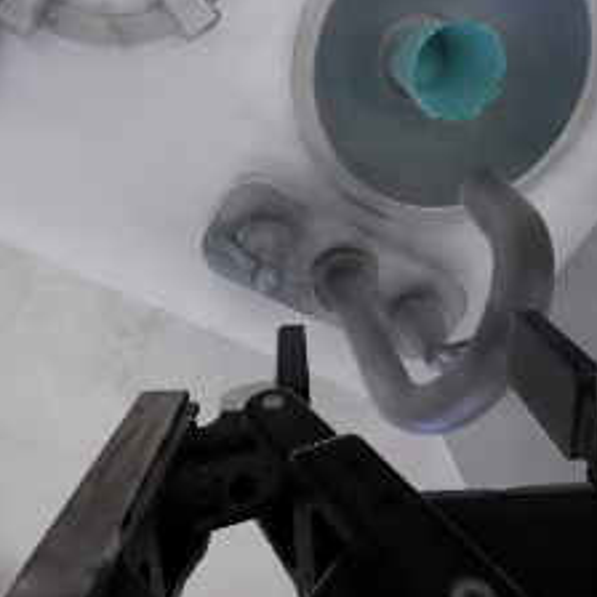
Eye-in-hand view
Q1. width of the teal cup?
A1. 6.2 centimeters

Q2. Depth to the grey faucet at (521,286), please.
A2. 19.4 centimeters

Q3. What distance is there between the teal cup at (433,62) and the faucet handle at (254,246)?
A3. 16.8 centimeters

